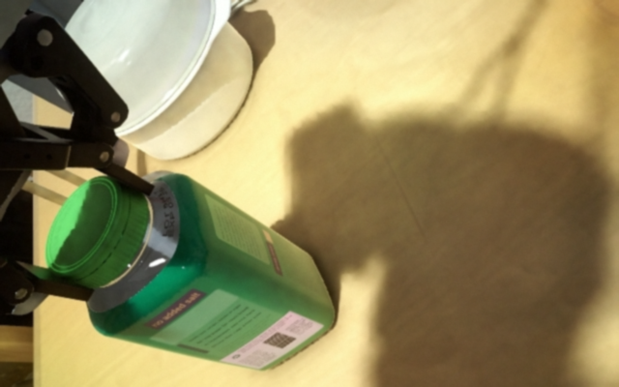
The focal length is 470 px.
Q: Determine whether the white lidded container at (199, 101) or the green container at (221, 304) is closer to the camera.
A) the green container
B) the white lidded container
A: A
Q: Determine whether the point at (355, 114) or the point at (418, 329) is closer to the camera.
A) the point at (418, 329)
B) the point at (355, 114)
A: A
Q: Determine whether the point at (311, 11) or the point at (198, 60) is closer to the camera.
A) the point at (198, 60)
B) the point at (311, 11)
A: A
